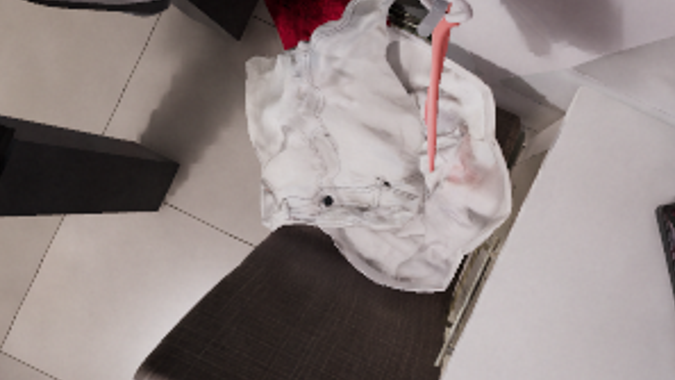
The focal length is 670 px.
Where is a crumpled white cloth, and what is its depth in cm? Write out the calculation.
Pixel: (362, 135)
Edge pixels: (321, 25), (350, 227)
Apparent size = sqrt((350 - 321)^2 + (227 - 25)^2) = 204 px
Physical size: about 30.6 cm
Distance from the camera = focal length * physical size / apparent size = 670 * 30.6 / 204 = 100.5 cm
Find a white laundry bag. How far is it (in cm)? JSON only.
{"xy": [494, 221], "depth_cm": 106.5}
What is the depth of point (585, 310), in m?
0.93
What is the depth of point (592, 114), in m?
0.93
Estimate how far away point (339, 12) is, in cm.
167.8
